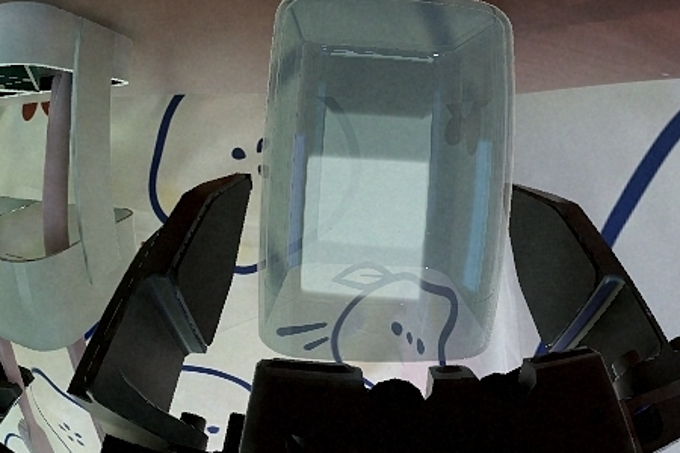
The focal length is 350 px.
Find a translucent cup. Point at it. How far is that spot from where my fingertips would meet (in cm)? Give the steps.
Where the fingertips would meet: pixel (384, 184), depth ≈ 10.7 cm
Translucent cup: pixel (395, 252), depth ≈ 8.4 cm
Forward = object depth - fingertip depth = 8.4 - 10.7 = -2.3 cm
Right of the fingertips ≈ 0.1 cm
Down from the fingertips ≈ 1.7 cm
Straight-line distance = sqrt(forward^2 + right^2 + down^2) = sqrt((-2.3)^2 + 0.1^2 + 1.7^2) = 2.9 cm
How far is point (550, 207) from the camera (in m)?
0.077
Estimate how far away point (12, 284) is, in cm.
7.0
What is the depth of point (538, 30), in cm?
9.8
